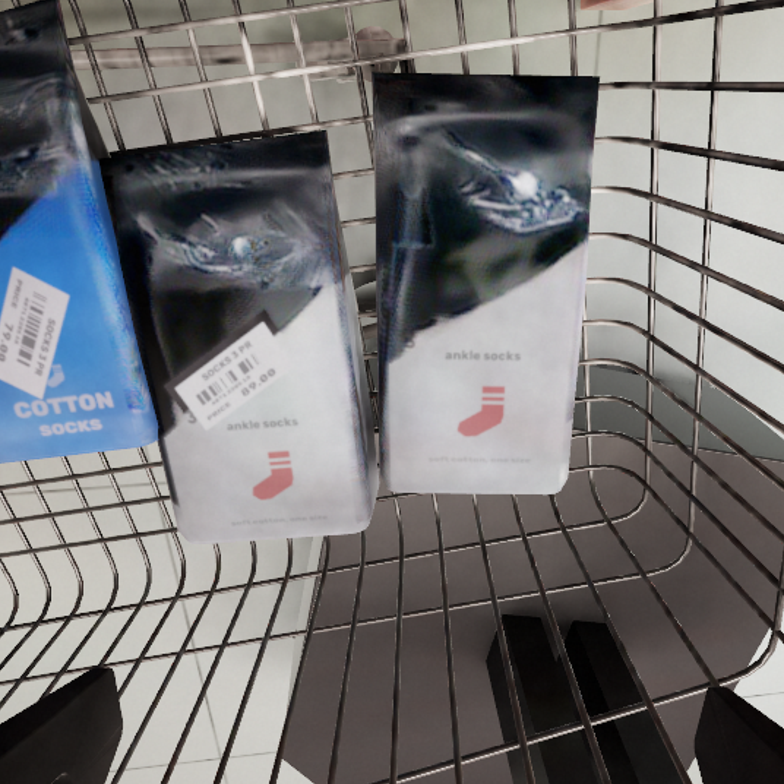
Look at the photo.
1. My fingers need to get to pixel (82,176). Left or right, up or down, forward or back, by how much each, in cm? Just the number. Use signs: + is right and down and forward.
[-14.5, -7.5, +20.5]
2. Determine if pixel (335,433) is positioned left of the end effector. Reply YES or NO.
YES
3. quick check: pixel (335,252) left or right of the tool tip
left
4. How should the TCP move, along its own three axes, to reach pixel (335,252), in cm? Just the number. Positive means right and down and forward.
[-4.2, -4.3, +20.9]
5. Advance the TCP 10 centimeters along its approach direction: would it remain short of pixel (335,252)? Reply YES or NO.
YES
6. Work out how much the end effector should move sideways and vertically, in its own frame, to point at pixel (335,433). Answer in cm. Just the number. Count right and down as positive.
[-4.5, +4.1]
